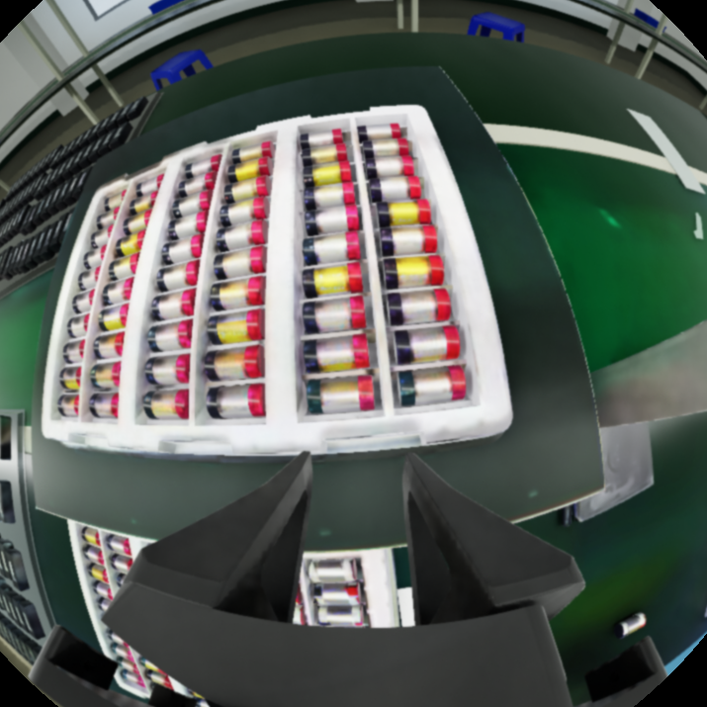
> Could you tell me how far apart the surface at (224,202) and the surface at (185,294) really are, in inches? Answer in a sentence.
In the real scene, the surface at (224,202) and the surface at (185,294) are separated by 3 inches, point to point.
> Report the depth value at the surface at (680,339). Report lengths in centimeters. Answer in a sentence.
The distance between the lens and the surface at (680,339) is 11 centimeters.
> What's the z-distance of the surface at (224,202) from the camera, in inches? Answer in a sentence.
Measured from the camera, the surface at (224,202) is 8 inches away.
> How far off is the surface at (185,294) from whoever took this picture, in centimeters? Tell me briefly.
The surface at (185,294) sits 18 centimeters from the camera.
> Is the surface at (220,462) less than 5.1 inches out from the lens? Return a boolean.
False
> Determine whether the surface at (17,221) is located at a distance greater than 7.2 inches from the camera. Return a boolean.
True
